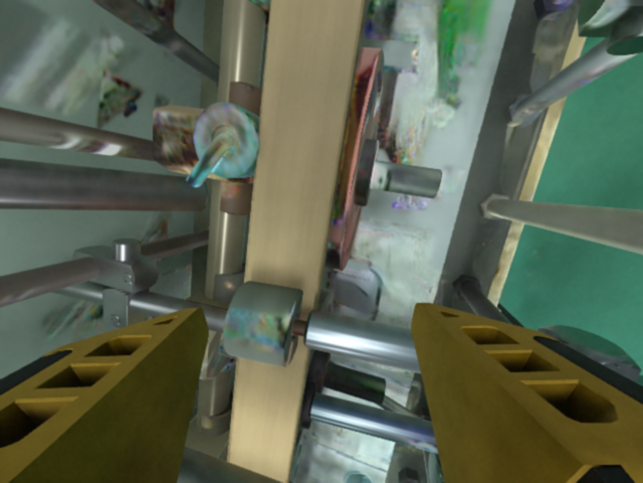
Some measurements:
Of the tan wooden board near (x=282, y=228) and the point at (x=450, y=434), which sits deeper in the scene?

the tan wooden board near (x=282, y=228)

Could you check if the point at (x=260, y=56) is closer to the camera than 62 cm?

yes

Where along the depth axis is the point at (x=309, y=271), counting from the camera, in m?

about 0.181 m

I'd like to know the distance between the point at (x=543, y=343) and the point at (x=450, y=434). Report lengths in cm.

about 3.3 cm

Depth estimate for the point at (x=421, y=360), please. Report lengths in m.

about 0.091 m

